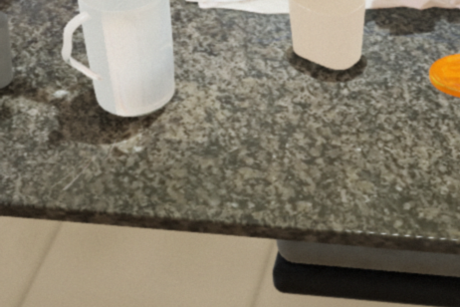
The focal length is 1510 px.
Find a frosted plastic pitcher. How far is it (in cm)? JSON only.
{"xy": [119, 45], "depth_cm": 203.2}
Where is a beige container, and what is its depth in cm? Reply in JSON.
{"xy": [319, 24], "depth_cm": 214.3}
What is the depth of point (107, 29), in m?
2.019
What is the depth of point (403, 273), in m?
2.795
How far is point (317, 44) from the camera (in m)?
2.172
